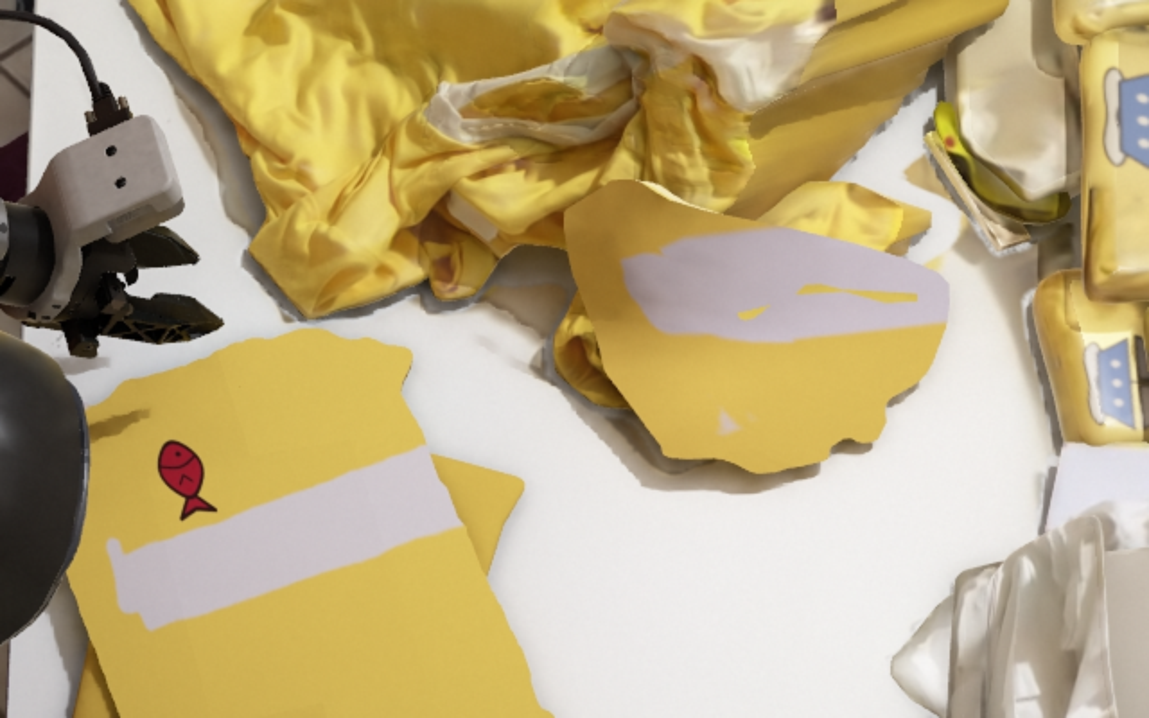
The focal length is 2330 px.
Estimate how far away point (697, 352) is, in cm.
131.1
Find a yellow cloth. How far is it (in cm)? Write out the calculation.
Pixel: (781, 323)
Endpoints: (750, 472), (752, 221)
Span in pixels = √((752 − 750)² + (472 − 221)²) = 251 px
Real span ≈ 14.0 cm
Distance from the camera = focal length × real span / span in pixels = 2330 × 14.0 / 251 = 130.0 cm
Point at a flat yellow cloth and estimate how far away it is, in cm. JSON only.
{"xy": [474, 489], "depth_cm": 126.0}
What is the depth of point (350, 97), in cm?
135.1
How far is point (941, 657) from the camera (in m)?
1.279
